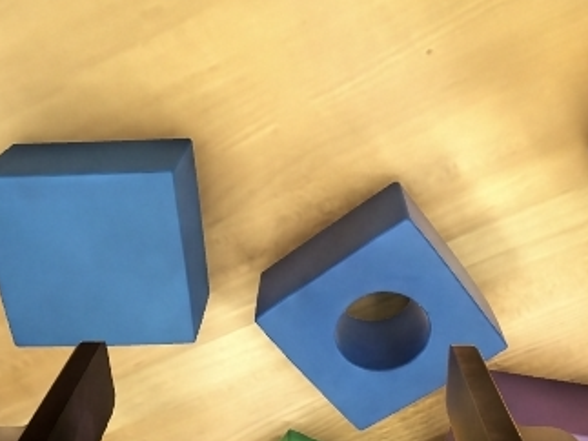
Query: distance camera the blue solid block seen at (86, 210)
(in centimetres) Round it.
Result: 23 cm
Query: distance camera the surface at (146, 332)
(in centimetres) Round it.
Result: 25 cm
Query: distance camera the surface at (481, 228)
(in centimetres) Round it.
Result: 27 cm
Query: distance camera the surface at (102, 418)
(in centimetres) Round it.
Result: 15 cm
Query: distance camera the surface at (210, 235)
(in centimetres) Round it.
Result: 27 cm
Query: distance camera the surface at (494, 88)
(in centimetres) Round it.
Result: 24 cm
